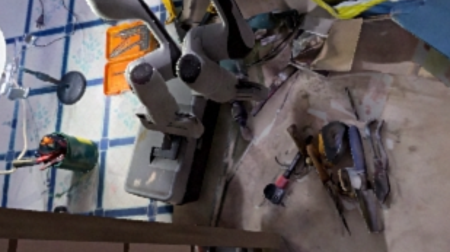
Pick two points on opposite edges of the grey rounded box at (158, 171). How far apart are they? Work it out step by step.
Real size ~ 19.2 cm
Endpoints: (151, 199), (167, 136)
Apparent size = sqrt((167 - 151)**2 + (199 - 136)**2) = 65 px
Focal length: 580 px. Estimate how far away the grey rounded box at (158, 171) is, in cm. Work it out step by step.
Distance from the camera = focal length * real size / apparent size = 580 * 19.2 / 65 = 171.3 cm
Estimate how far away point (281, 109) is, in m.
1.847
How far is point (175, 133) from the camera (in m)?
1.726
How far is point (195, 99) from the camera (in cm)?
179.1
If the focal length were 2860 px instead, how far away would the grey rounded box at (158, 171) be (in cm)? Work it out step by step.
Distance from the camera = focal length * real size / apparent size = 2860 * 19.2 / 65 = 844.8 cm
